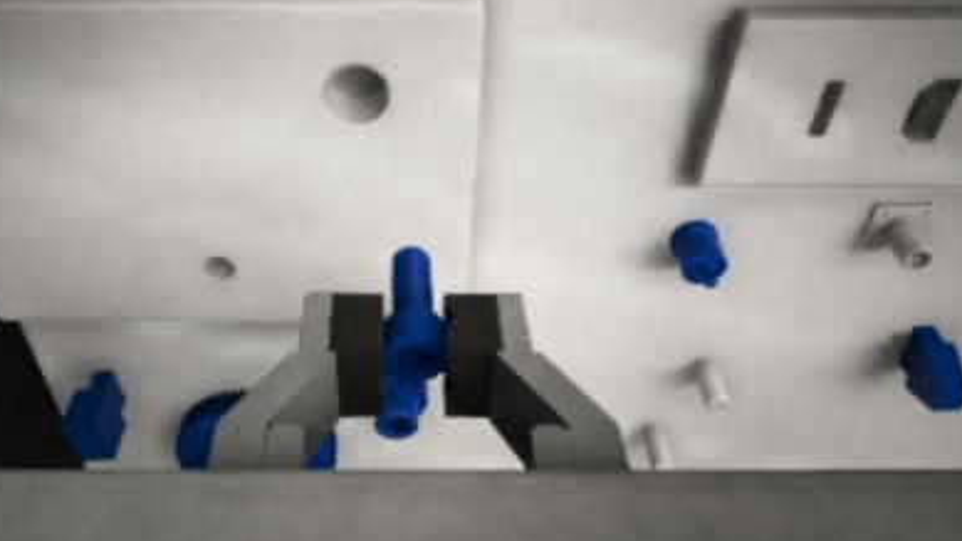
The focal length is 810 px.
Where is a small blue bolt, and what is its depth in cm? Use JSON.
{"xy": [421, 324], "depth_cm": 14.7}
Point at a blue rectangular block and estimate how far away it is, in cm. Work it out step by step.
Pixel: (95, 411)
Edges: (93, 375), (93, 461)
Size in the image = 461 − 375 = 86 px
True size ≈ 3.1 cm
Distance = focal length × true size ÷ size in the image = 810 × 3.1 ÷ 86 = 29.2 cm
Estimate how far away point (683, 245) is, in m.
0.25
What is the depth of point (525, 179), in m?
0.24
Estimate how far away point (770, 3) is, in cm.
20.2
